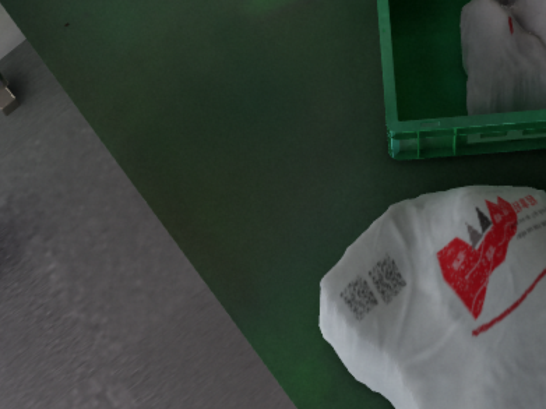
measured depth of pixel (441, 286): 172 centimeters
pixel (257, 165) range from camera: 188 centimeters
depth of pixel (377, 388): 175 centimeters
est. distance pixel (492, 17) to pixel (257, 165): 38 centimeters
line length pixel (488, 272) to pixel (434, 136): 20 centimeters
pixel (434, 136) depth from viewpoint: 177 centimeters
